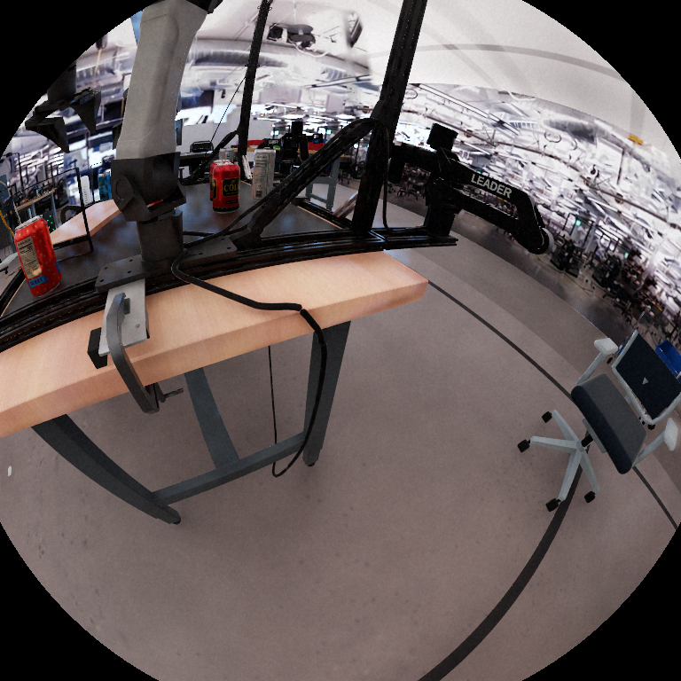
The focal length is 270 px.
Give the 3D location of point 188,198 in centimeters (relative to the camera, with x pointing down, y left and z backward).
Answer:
(-45.5, 48.6, -67.0)

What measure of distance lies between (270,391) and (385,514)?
29.22 inches

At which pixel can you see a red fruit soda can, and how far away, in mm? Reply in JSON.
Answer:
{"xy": [44, 281], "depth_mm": 216}

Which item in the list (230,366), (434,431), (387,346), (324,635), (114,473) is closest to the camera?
(114,473)

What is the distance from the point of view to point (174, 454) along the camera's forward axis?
86.4 cm

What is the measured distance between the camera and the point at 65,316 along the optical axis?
0.205 metres

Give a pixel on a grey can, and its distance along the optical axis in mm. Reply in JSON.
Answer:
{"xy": [262, 165], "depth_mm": 566}

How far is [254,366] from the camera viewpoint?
4.263 feet

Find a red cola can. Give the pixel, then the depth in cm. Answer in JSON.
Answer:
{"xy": [230, 181], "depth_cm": 49.0}

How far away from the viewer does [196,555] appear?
23.54 inches

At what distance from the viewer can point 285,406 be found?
1155 millimetres

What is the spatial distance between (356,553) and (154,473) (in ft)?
2.696

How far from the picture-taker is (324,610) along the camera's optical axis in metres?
0.539

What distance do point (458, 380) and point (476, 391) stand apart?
12.7cm

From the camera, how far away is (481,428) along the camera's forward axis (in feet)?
3.935

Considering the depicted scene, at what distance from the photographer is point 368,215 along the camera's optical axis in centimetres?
47.3

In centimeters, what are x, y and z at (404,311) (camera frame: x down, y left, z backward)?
(-21.2, -47.4, -191.4)

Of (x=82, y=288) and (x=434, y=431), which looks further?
(x=434, y=431)

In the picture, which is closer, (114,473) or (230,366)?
(114,473)

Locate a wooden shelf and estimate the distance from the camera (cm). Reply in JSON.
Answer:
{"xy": [78, 233], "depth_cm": 31.6}

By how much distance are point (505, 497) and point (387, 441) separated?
0.645 m
